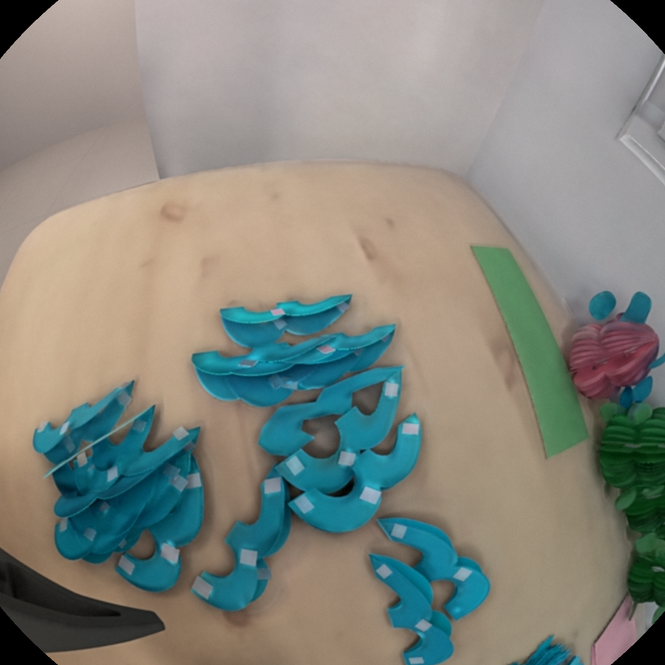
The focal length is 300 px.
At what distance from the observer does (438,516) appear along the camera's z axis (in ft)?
0.500

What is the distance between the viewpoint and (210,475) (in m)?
0.147

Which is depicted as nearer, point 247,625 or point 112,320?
point 247,625

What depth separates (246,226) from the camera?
24.7cm

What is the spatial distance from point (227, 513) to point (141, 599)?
0.087 meters

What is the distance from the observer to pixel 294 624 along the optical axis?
108mm

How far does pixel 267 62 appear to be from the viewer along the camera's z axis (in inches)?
8.41

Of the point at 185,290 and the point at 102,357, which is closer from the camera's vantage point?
the point at 102,357

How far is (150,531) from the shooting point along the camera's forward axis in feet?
0.392

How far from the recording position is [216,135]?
0.900 ft

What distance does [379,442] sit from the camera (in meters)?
0.167

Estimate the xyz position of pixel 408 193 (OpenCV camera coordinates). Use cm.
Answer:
(8.9, -16.3, 31.6)

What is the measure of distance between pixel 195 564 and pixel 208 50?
417 mm

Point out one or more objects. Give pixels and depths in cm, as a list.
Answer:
- green paper strip [503,279]: 26.6 cm
- green honeycomb ornament [623,458]: 14.8 cm

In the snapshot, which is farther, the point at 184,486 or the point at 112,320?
the point at 112,320

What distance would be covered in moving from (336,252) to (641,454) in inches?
12.77

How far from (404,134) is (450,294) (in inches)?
9.89

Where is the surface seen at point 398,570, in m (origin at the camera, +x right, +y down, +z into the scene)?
(0.037, 0.135, 0.128)
